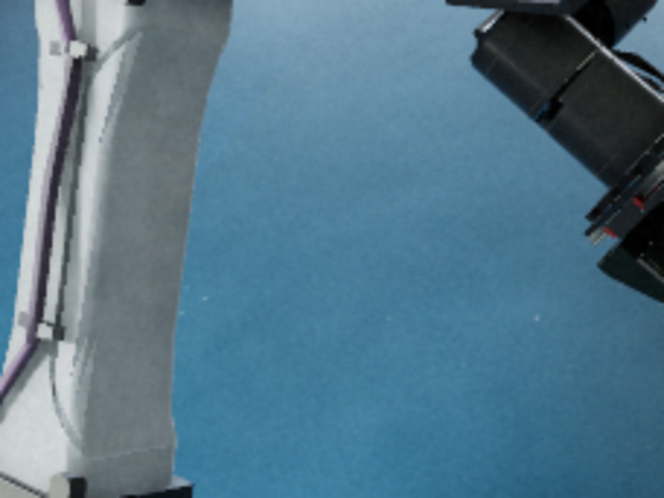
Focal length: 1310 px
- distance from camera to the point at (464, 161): 997 millimetres
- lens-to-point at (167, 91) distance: 487 millimetres
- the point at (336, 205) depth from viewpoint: 983 millimetres
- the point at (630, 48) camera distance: 1102 millimetres
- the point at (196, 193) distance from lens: 1049 millimetres
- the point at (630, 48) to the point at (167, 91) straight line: 699 millimetres
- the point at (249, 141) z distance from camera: 1109 millimetres
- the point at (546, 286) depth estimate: 834 millimetres
